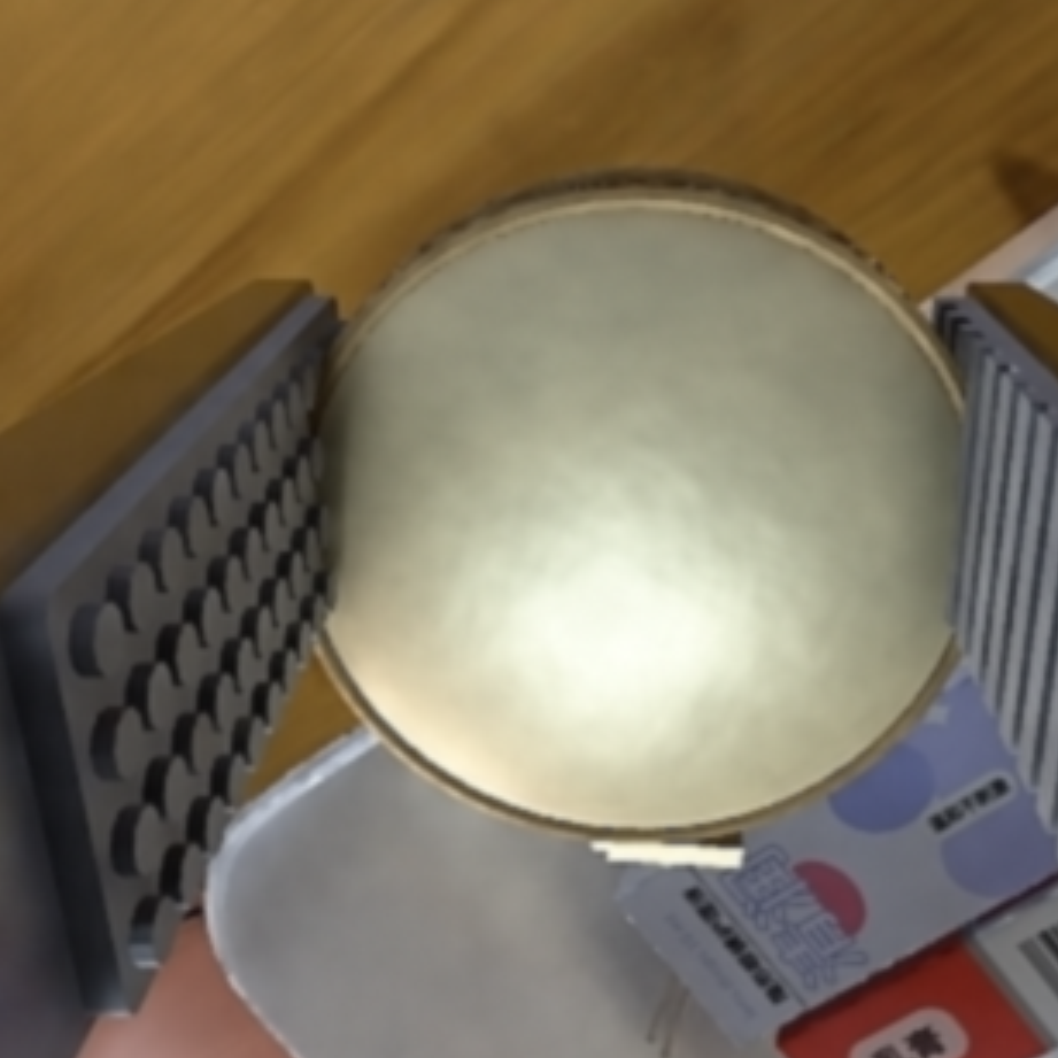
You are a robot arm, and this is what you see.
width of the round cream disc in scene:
45 millimeters
